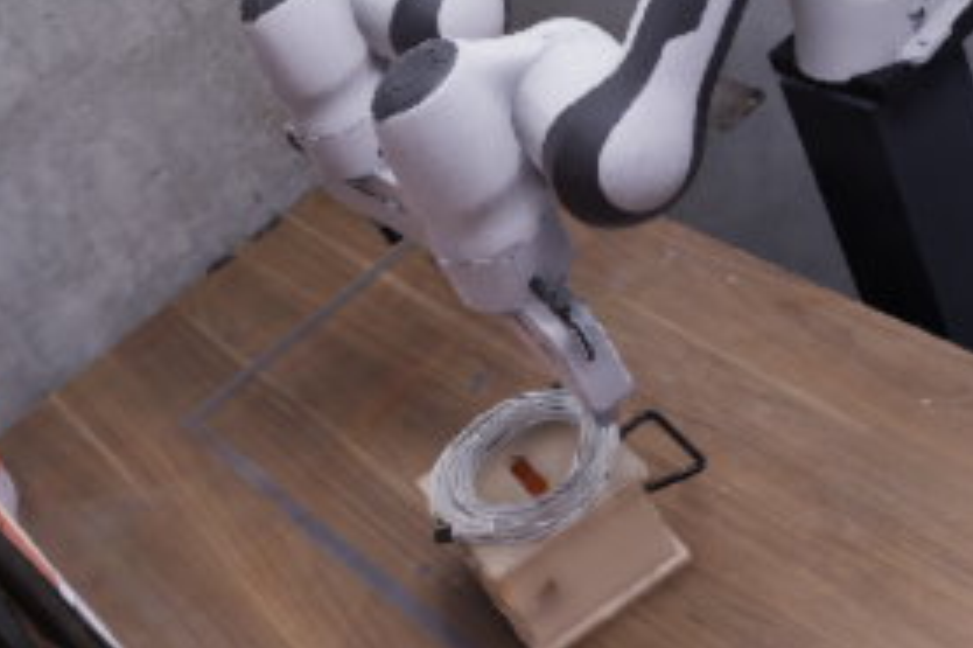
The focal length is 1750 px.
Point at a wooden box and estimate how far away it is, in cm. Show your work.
Pixel: (610, 544)
Edge pixels: (498, 609), (703, 459)
Span in the image = √((703 - 498)² + (609 - 459)²) = 254 px
Actual span ≈ 21.2 cm
Depth = focal length · actual span / span in the image = 1750 · 21.2 / 254 = 146.1 cm
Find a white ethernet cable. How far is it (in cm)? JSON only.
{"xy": [477, 446], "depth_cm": 141.7}
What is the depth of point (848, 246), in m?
2.021
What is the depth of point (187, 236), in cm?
204.1
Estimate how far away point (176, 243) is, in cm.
203.6
